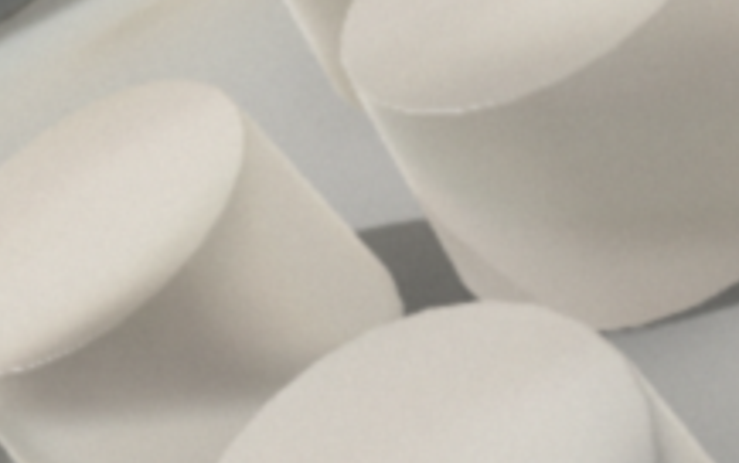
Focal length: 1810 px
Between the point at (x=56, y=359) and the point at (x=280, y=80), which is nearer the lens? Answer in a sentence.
Of the point at (x=280, y=80) and the point at (x=56, y=359), the lower depth value goes to the point at (x=56, y=359).
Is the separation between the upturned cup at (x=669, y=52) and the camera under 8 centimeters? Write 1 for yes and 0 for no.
0
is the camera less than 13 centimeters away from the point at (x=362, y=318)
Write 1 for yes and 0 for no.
0
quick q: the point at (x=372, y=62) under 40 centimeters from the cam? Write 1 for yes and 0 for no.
1
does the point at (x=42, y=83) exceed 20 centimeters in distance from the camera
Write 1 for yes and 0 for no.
1
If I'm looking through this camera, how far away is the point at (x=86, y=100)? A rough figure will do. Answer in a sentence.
From the viewpoint of this photo, the point at (x=86, y=100) is 30 centimeters away.
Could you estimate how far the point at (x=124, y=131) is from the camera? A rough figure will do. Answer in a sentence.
From the viewpoint of this photo, the point at (x=124, y=131) is 22 centimeters away.
